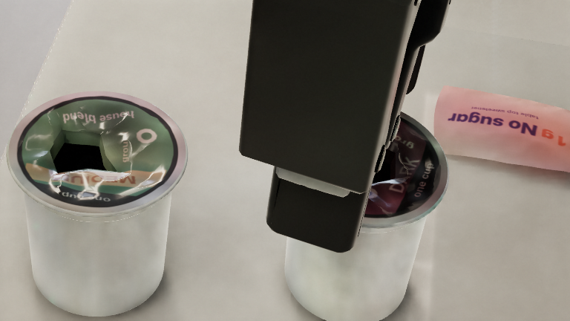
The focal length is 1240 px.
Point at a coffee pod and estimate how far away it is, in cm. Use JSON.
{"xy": [84, 142], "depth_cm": 33.1}
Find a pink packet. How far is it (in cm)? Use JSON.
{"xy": [471, 126], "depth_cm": 40.8}
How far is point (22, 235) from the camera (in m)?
0.359
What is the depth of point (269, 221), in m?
0.297
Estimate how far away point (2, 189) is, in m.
0.372
